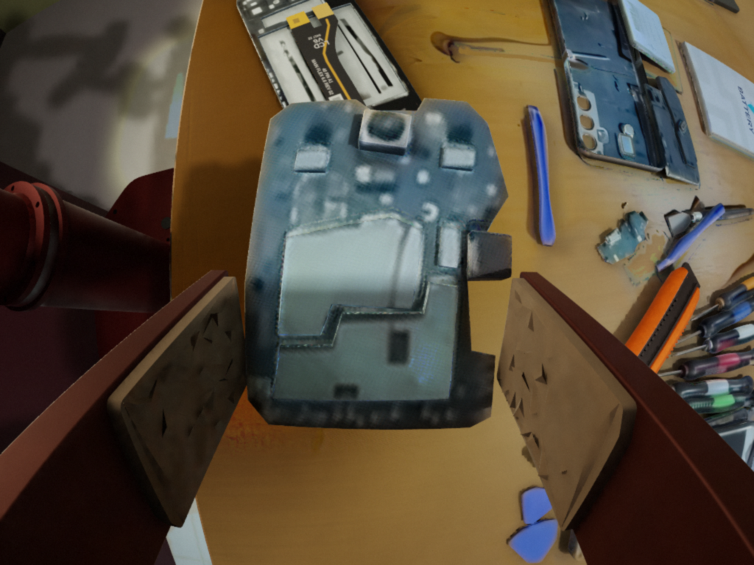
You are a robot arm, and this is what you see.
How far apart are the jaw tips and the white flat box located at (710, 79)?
38.4 cm.
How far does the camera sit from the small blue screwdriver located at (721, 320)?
19.2 cm.
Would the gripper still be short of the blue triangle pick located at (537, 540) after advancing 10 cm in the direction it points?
No.
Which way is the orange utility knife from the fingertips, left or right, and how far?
17.1 cm to the right.
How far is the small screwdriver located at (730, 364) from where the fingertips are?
28.3 cm.
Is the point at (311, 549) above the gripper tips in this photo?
No.
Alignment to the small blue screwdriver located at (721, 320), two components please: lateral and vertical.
24.1 cm to the right, 5.9 cm down.
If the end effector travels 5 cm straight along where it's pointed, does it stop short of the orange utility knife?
Yes.
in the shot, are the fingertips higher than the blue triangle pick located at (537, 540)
Yes.
